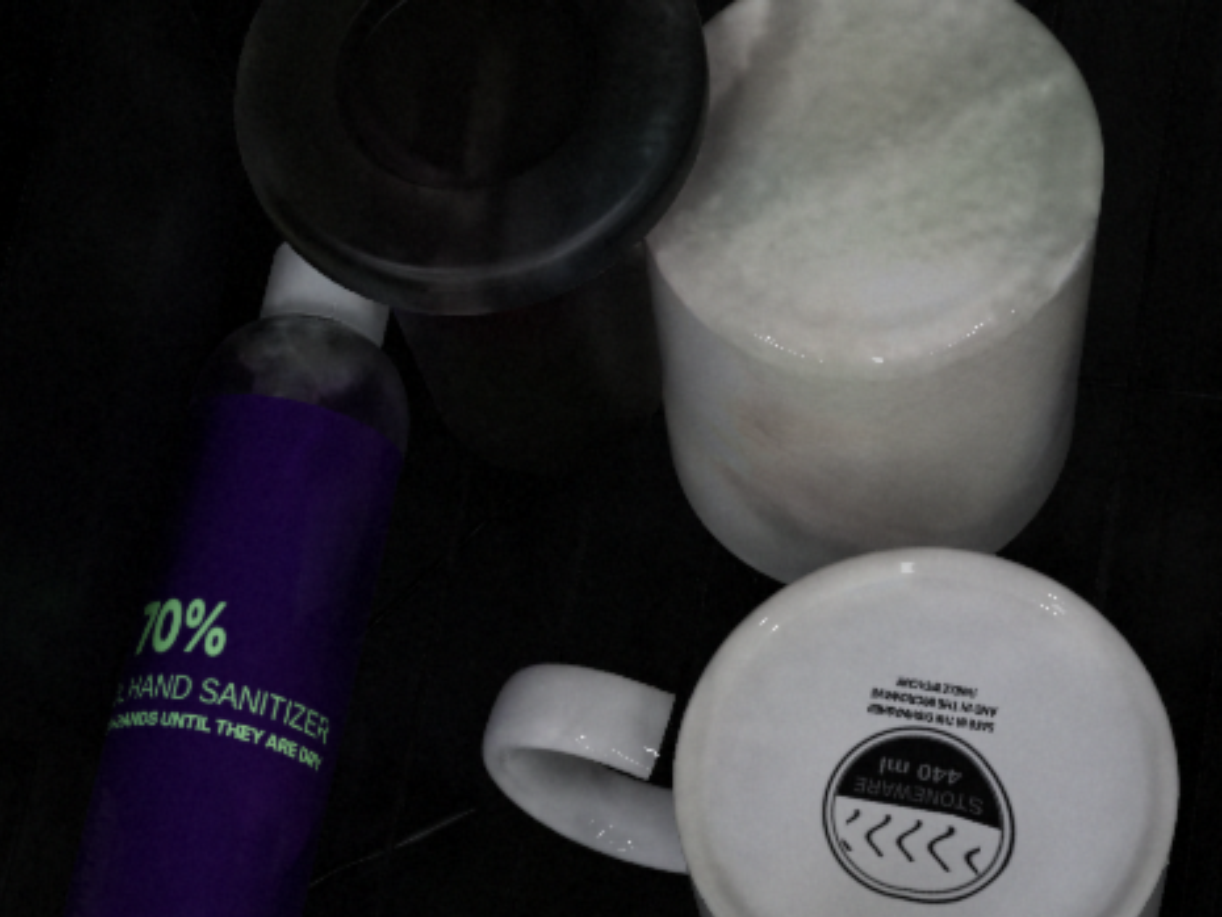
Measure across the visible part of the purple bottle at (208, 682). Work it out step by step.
Actual size ≈ 4.7 cm
Endpoints: (123, 663), (346, 715)
Size in the image = sqrt((346 - 123)^2 + (715 - 663)^2) = 229 px
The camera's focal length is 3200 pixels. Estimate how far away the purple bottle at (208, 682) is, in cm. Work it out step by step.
Distance = focal length * actual size / size in the image = 3200 * 4.7 / 229 = 65.7 cm
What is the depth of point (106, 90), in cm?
62.9
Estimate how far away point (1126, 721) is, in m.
0.546
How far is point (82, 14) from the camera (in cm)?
61.3
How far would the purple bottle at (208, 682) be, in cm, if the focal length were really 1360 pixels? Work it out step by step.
Distance = focal length * actual size / size in the image = 1360 * 4.7 / 229 = 27.9 cm
